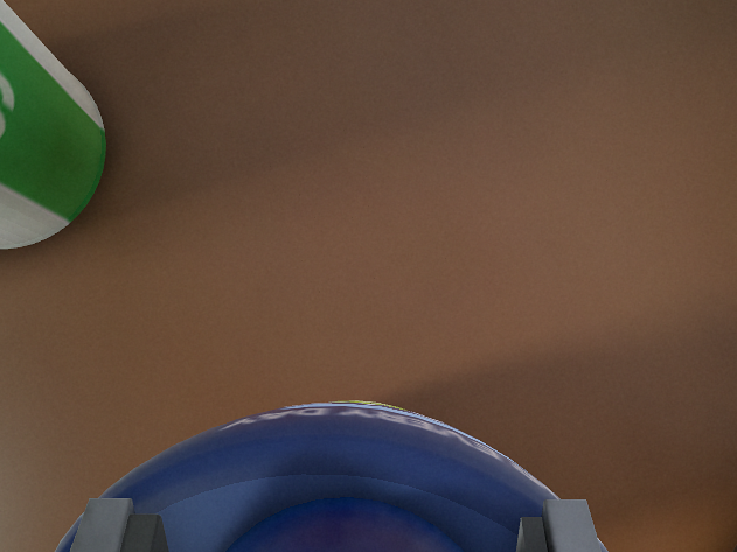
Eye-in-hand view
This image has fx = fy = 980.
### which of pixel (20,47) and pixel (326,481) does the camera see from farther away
pixel (20,47)

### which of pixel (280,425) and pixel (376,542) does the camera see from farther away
pixel (280,425)

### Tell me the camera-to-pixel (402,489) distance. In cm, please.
11.8

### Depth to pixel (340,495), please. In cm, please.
11.8

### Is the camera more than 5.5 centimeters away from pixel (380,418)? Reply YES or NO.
YES

